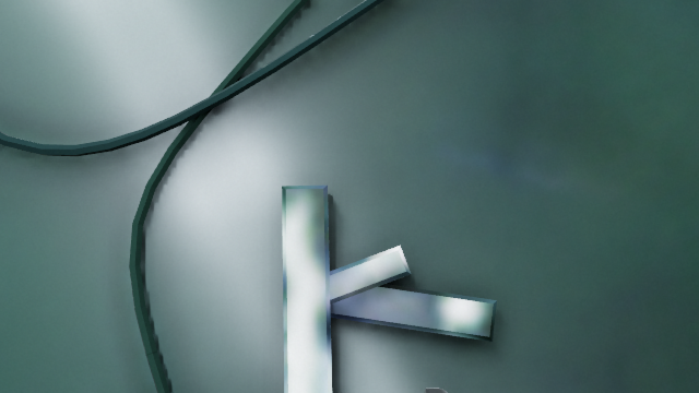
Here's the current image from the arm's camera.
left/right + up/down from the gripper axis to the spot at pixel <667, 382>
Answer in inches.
2.6 inches right, 0.5 inches down
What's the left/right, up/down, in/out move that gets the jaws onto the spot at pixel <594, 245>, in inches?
2.1 inches right, 0.4 inches up, 1.6 inches forward
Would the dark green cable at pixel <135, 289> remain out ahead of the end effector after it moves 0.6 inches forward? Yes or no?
yes
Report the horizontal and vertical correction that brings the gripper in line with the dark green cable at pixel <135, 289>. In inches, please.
1.6 inches left, 0.2 inches up
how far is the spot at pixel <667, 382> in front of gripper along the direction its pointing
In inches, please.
around 1.0 inches
